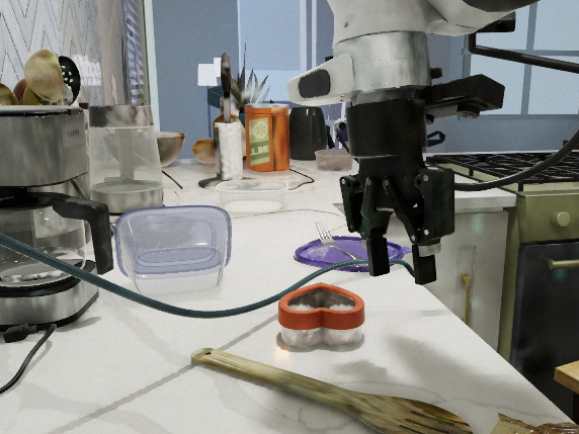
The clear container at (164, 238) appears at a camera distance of 772 mm.
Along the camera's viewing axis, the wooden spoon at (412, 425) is 474 mm out.
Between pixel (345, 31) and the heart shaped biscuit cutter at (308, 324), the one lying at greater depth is the heart shaped biscuit cutter at (308, 324).
